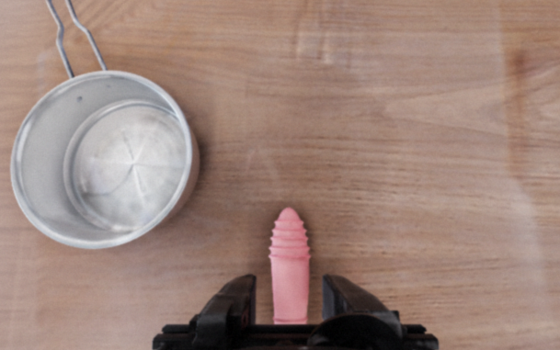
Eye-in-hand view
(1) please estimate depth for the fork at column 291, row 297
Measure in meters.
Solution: 0.125 meters
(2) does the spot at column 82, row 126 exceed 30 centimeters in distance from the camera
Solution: no
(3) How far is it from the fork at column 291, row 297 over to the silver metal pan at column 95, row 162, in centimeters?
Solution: 15.4 centimeters
